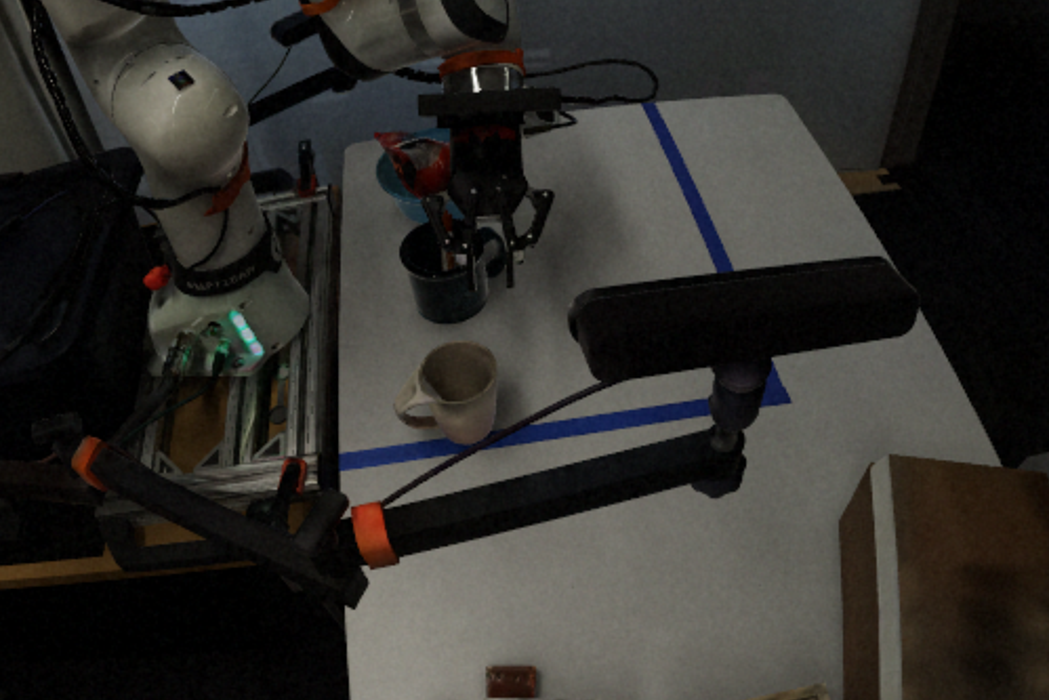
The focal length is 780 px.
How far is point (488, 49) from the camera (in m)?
0.735
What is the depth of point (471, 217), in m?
0.770
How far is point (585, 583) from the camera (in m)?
0.770
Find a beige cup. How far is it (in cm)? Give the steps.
Pixel: (467, 377)
Opposite edges: (438, 428), (469, 340)
Span in pixels = √((469 - 438)² + (428 - 340)²) = 93 px
Physical span ≈ 9.9 cm
Depth = focal length × physical span / span in pixels = 780 × 9.9 / 93 = 83.0 cm
